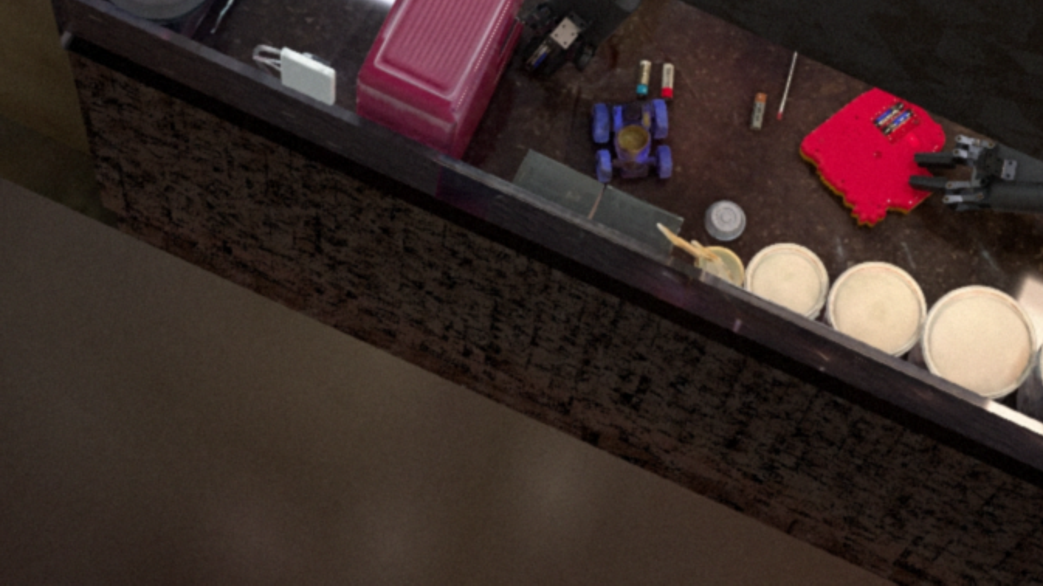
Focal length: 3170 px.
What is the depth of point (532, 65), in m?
4.311
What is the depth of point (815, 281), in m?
4.153
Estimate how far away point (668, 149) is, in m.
4.260
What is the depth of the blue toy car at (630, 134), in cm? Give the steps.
Real size ≈ 10.2 cm
Opposite edges: (628, 101), (633, 176)
Size in the image = √((633 - 628)² + (176 - 101)²) = 75 px
Depth = focal length × real size / size in the image = 3170 × 10.2 / 75 = 431.1 cm
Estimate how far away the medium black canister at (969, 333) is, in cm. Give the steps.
Real size ≈ 15.0 cm
Opposite edges: (927, 314), (1033, 362)
Size in the image = √((1033 - 927)² + (362 - 314)²) = 116 px
Depth = focal length × real size / size in the image = 3170 × 15.0 / 116 = 409.9 cm
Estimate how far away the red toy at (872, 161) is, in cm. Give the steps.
Real size ≈ 17.0 cm
Opposite edges: (834, 193), (928, 116)
Size in the image = √((928 - 834)² + (193 - 116)²) = 122 px
Depth = focal length × real size / size in the image = 3170 × 17.0 / 122 = 441.7 cm
